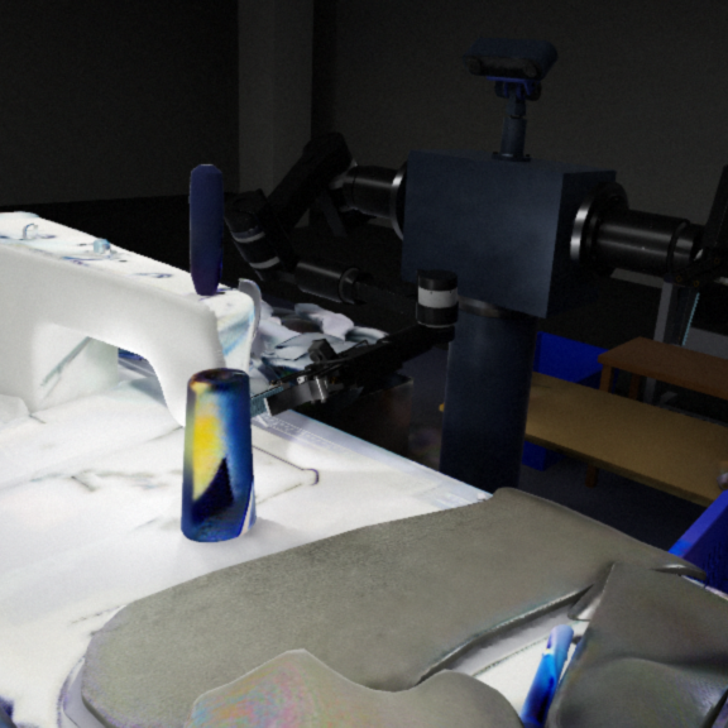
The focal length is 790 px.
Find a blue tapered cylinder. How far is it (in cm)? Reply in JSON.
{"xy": [230, 450], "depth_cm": 80.1}
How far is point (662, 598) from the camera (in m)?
0.759
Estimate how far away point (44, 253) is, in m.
0.964
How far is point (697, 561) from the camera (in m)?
1.230
